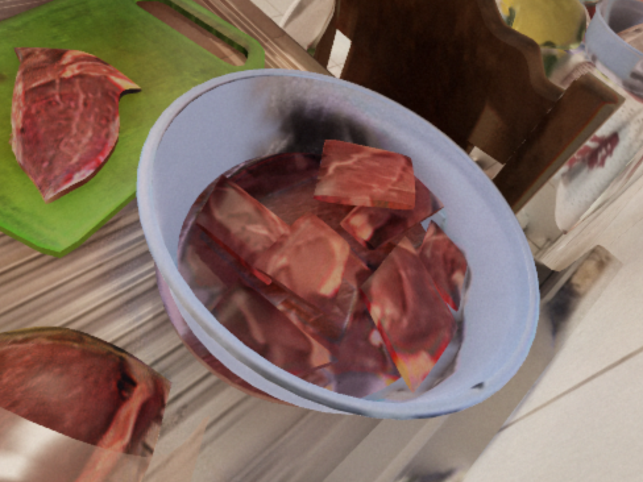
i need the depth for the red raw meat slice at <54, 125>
Somewhere near 367mm.
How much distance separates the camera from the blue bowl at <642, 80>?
Roughly 964mm.
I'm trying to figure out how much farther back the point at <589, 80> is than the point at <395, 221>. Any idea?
The point at <589, 80> sits 98mm further back.
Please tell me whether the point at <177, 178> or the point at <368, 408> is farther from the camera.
It would be the point at <177, 178>.
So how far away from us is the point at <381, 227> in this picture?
Maybe 359mm.
